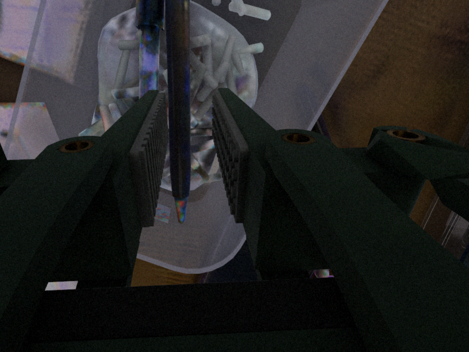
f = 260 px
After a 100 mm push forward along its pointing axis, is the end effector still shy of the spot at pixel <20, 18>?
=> No
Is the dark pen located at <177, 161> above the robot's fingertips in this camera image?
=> No
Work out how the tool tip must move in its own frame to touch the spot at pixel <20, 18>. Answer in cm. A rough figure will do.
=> Left by 10 cm, then up by 4 cm, then forward by 6 cm
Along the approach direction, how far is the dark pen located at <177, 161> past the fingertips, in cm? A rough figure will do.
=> 1 cm
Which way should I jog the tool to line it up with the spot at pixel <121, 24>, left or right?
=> Left
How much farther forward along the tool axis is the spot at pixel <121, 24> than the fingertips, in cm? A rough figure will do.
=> 5 cm
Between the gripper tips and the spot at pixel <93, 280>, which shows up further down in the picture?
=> The spot at pixel <93, 280>
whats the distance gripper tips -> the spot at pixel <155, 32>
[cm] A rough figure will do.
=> 5 cm
